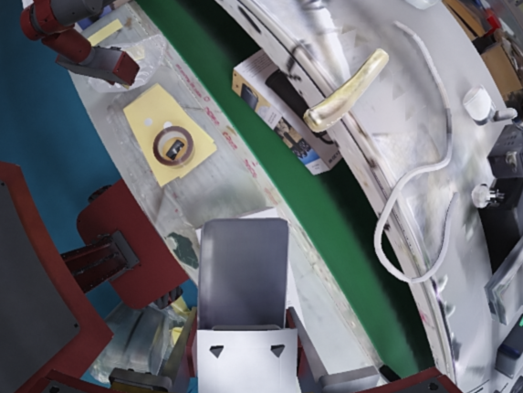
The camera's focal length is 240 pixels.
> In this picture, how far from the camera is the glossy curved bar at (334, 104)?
In this image, the depth of the glossy curved bar at (334, 104) is roughly 19.6 centimetres.
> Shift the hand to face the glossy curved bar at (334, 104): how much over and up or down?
To aim the arm at the glossy curved bar at (334, 104), jog it 8.2 centimetres right and 16.2 centimetres up.
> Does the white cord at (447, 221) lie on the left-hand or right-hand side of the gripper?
With respect to the fingers, the white cord is located on the right.
